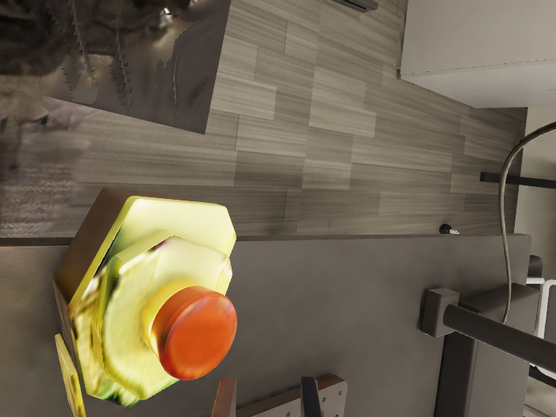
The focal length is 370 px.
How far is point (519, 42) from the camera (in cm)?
142.7
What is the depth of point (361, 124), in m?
1.715
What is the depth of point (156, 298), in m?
0.185
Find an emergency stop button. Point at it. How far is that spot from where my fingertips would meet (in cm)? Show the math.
Where the fingertips would meet: at (268, 402), depth ≈ 15.2 cm
Emergency stop button: at (111, 304), depth ≈ 17.6 cm
Ahead = object depth - fingertip depth = 17.6 - 15.2 = 2.4 cm
Right of the fingertips ≈ -7.5 cm
Down from the fingertips ≈ -3.1 cm
Total distance = sqrt(ahead^2 + right^2 + down^2) = sqrt(2.4^2 + (-7.5)^2 + (-3.1)^2) = 8.5 cm
